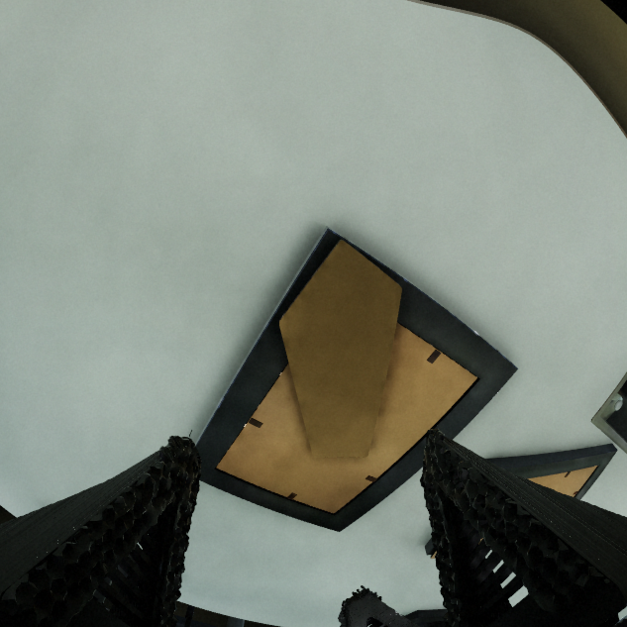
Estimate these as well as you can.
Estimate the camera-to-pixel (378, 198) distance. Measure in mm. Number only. 147
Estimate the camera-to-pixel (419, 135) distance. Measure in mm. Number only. 134
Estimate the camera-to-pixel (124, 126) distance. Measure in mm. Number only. 128
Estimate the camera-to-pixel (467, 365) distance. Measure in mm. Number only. 167
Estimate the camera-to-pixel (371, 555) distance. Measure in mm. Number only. 270
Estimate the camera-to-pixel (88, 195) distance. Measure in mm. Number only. 141
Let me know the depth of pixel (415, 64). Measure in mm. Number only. 120
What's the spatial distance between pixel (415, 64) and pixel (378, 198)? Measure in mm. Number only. 75
